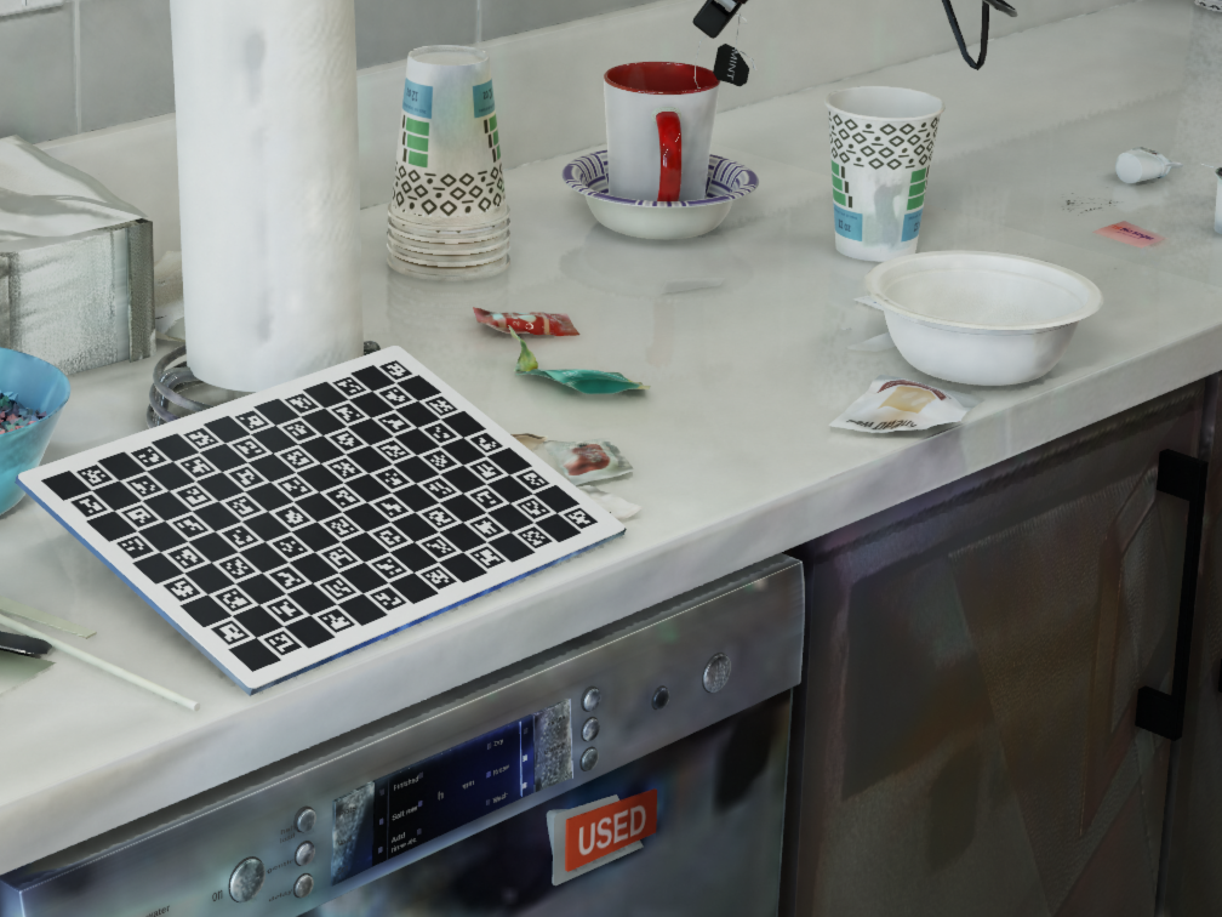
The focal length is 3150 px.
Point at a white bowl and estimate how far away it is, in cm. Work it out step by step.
Position in the image: (963, 332)
Opposite edges: (883, 313), (1077, 323)
Apparent span = √((1077 − 883)² + (323 − 313)²) = 194 px
Real span ≈ 12.7 cm
Distance from the camera = focal length × real span ÷ apparent span = 3150 × 12.7 ÷ 194 = 206.2 cm
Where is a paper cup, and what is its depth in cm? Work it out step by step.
Position in the image: (900, 132)
Opposite edges: (831, 174), (928, 174)
Apparent span = 928 − 831 = 97 px
Real span ≈ 7.1 cm
Distance from the camera = focal length × real span ÷ apparent span = 3150 × 7.1 ÷ 97 = 230.6 cm
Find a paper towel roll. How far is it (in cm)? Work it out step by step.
Position in the image: (275, 26)
Opposite edges: (177, 154), (358, 145)
Apparent span = √((358 − 177)² + (154 − 145)²) = 181 px
Real span ≈ 11.1 cm
Distance from the camera = focal length × real span ÷ apparent span = 3150 × 11.1 ÷ 181 = 193.2 cm
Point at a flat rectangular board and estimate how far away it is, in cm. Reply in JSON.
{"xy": [331, 568], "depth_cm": 174.1}
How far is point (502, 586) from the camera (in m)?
1.774
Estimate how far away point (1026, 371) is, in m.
2.078
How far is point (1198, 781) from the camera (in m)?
2.403
